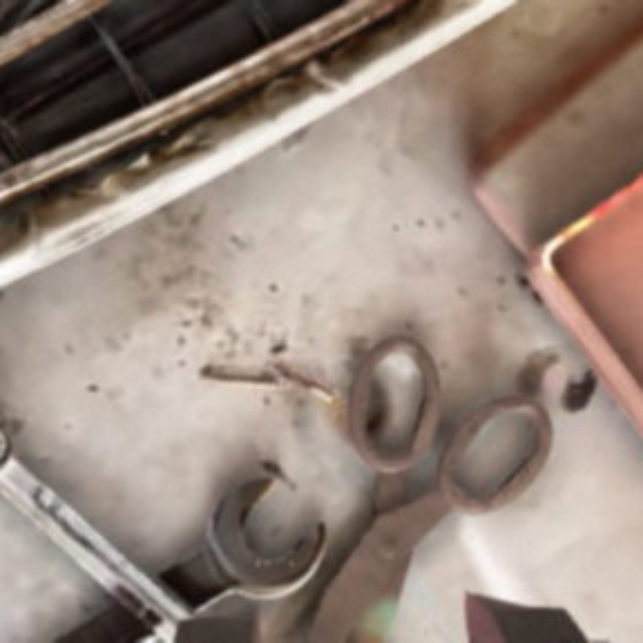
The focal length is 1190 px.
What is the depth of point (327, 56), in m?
0.326
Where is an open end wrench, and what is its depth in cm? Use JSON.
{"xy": [224, 545], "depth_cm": 34.7}
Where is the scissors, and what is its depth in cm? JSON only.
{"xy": [378, 557], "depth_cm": 35.0}
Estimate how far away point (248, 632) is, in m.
0.186
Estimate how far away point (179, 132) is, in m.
0.335
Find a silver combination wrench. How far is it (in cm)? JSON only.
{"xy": [1, 478], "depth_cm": 34.4}
